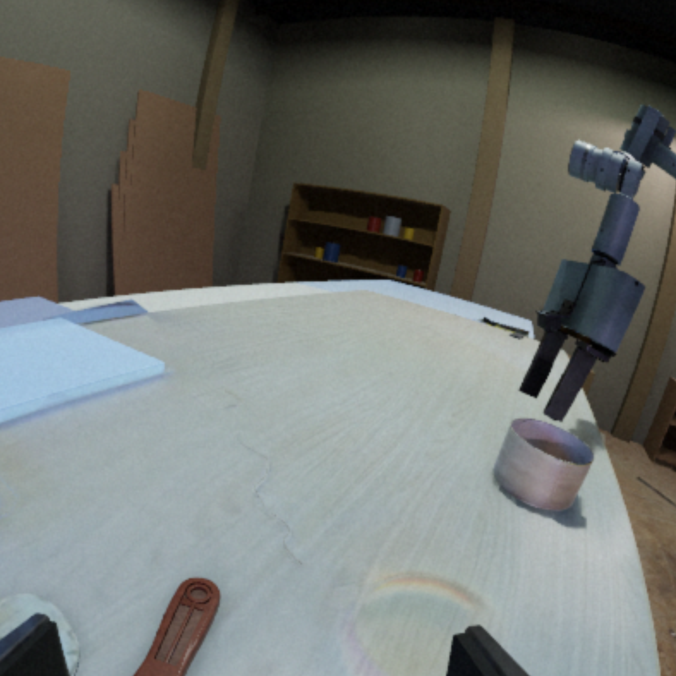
[INFO] pixel x=537, y=440 z-depth: 52.3cm.
[INFO] pixel x=124, y=652 z-depth: 17.3cm.
[INFO] pixel x=117, y=410 z-depth: 44.4cm.
[INFO] pixel x=314, y=443 z-depth: 47.6cm.
[INFO] pixel x=419, y=335 z-depth: 122.8cm.
[INFO] pixel x=234, y=630 z-depth: 21.3cm.
